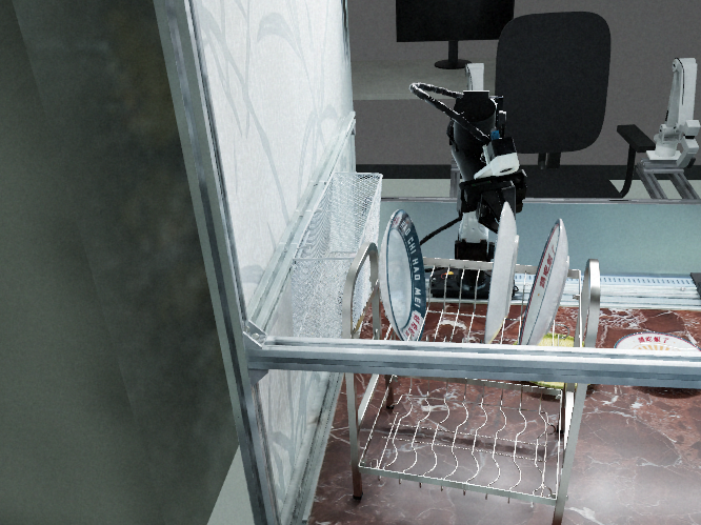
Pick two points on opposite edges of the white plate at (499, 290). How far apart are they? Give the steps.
Actual size ≈ 17.1 cm
Edge pixels: (493, 338), (512, 211)
Apparent size = √((512 − 493)² + (338 − 211)²) = 128 px
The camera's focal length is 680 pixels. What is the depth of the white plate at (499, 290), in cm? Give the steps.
Distance = focal length × actual size ÷ apparent size = 680 × 17.1 ÷ 128 = 90.8 cm
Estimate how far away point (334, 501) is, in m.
1.106
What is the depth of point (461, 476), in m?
1.137
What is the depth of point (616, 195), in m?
2.722
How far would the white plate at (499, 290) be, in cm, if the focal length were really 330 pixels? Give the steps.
Distance = focal length × actual size ÷ apparent size = 330 × 17.1 ÷ 128 = 44.1 cm
